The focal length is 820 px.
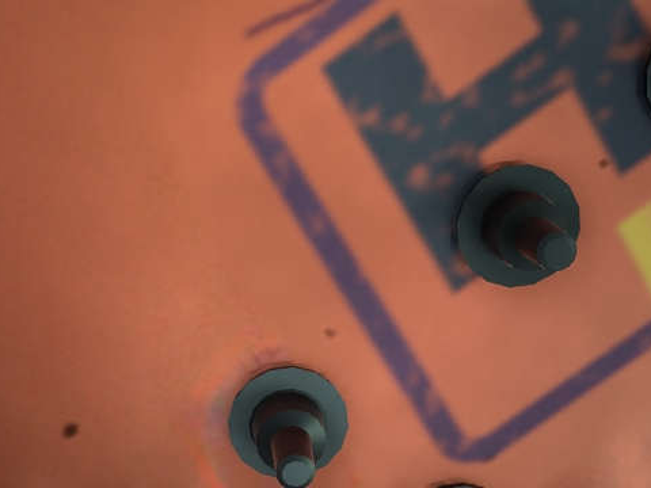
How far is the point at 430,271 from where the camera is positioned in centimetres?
9.6

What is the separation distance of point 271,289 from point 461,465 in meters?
0.033

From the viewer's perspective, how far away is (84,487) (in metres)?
0.098

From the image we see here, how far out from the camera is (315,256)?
0.094 m

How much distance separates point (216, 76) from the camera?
0.088 meters

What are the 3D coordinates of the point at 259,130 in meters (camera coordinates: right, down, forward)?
(-0.007, -0.012, 0.090)

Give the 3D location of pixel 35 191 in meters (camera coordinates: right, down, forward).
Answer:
(-0.032, -0.006, 0.089)

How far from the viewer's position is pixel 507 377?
10.0cm

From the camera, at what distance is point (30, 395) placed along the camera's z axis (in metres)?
0.094

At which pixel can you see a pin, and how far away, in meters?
(266, 427), 0.092 meters

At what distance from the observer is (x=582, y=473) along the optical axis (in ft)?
0.343

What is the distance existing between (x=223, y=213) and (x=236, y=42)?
0.061 ft

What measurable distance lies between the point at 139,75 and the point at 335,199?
0.025 meters

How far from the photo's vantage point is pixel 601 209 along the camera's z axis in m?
0.096

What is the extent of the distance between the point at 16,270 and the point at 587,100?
67mm
